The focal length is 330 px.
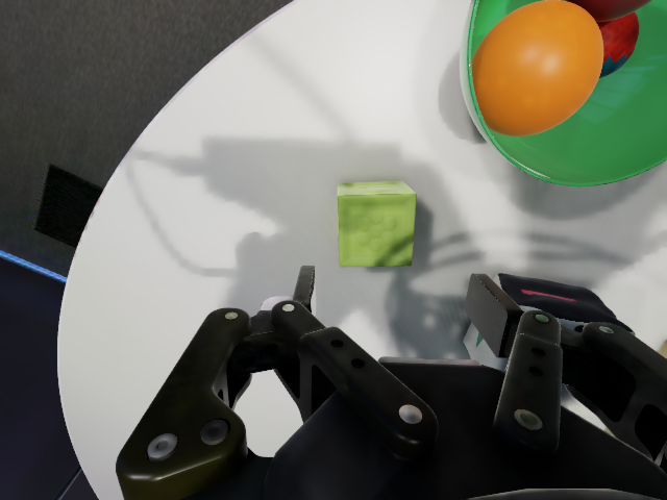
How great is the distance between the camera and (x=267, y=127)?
0.857 feet

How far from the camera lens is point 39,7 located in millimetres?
860

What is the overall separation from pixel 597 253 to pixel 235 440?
346mm

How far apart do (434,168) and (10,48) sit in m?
1.228

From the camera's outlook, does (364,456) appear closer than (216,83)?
Yes

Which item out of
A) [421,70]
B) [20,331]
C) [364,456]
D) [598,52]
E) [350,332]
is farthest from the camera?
[20,331]

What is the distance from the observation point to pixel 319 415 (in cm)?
7.8

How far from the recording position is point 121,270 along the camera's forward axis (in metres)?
0.308

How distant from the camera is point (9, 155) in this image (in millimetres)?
993

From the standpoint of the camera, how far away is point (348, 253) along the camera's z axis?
9.57 inches

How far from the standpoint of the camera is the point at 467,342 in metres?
0.315

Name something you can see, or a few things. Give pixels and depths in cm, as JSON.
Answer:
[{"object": "orange fruit", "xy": [564, 67], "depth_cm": 17.0}, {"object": "light green cube", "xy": [384, 223], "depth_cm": 23.4}]

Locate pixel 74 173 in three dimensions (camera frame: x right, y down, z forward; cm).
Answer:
(-78.7, -23.3, 101.1)

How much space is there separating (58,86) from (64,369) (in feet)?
3.110

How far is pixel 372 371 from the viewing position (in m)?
0.082

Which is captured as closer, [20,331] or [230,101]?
[230,101]

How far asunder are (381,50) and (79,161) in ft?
3.627

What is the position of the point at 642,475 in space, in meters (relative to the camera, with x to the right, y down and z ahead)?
(0.062, 0.045, 0.067)
